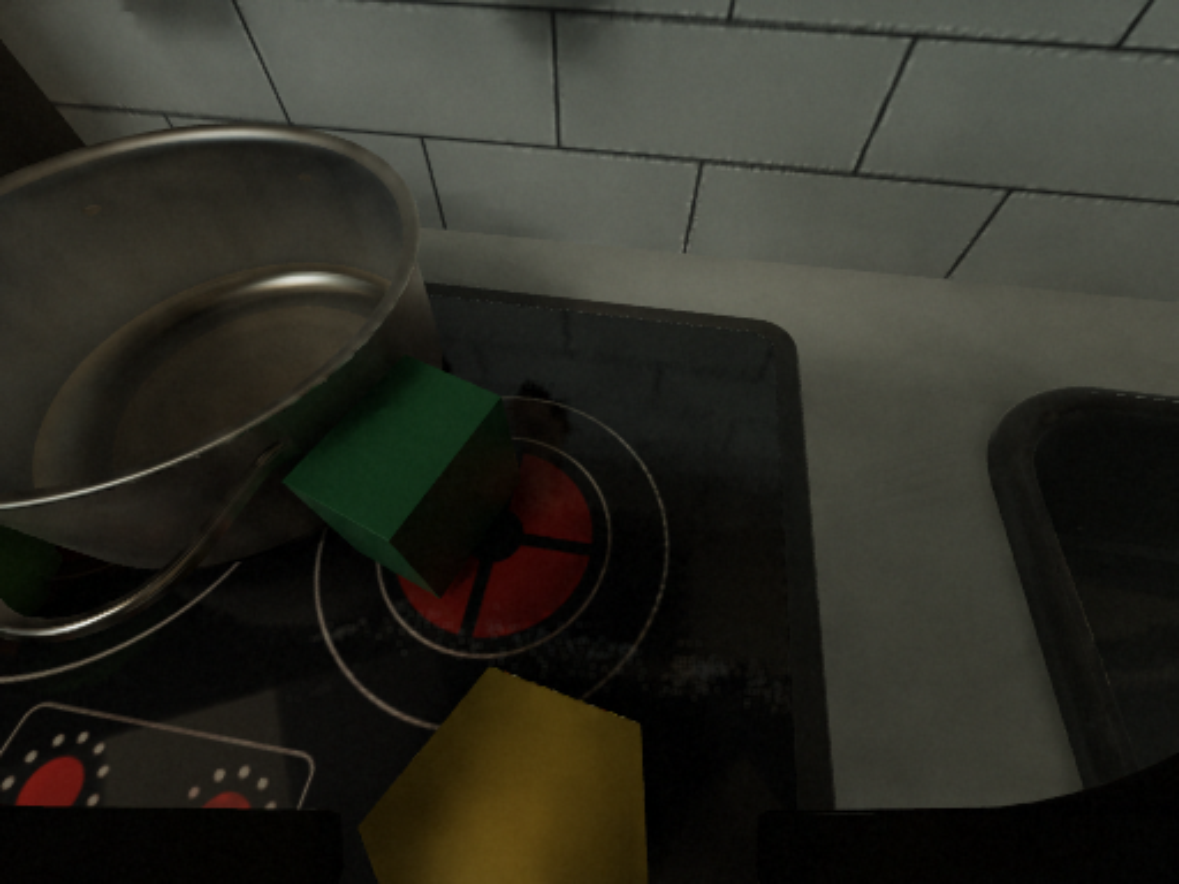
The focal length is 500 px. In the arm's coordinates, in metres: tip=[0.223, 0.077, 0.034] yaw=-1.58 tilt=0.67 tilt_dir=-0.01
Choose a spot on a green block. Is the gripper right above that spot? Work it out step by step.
Green block: pixel (438, 486)
Where the gripper would land: (553, 831)
Gap right in the image: about -0.023 m
Gap up in the image: about 0.058 m
Image right, in the arm's axes = (cos(yaw), sin(yaw)) = (cos(-1.58), sin(-1.58)) = (-0.009, -1.000)
Image up, in the arm's axes = (-sin(yaw), cos(yaw)) = (1.000, -0.009)
Move = gap right * image right + gap up * image up = -0.023 * (-0.009, -1.000) + 0.058 * (1.000, -0.009) = (0.058, 0.022) m
New position = tip + move = (0.223, 0.077) + (0.058, 0.022) = (0.281, 0.099) m
Distance to move = sqrt(0.058^2 + 0.022^2) = 0.062 m
Lined up (within 0.02 m)? 0.062 >= 0.02, so no
